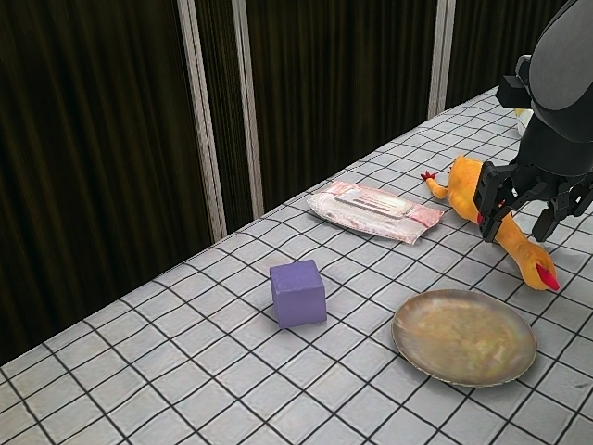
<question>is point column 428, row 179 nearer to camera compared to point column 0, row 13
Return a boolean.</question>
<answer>False</answer>
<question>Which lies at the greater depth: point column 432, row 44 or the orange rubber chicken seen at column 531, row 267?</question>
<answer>Point column 432, row 44</answer>
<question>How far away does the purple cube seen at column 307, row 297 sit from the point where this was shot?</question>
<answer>54.9 cm</answer>
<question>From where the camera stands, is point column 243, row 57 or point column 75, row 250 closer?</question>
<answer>Point column 75, row 250</answer>
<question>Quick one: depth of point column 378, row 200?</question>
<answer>74.0 cm</answer>
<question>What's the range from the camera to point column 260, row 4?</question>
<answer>129.6 cm</answer>
